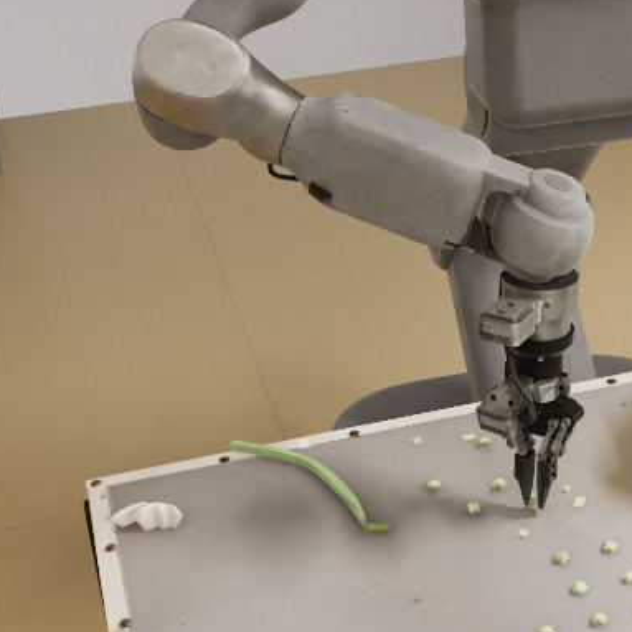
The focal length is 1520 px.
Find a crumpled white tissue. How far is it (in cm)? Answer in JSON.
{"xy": [155, 512], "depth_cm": 154.9}
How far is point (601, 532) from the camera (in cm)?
152.5
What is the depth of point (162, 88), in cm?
136.0
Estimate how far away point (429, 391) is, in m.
2.33
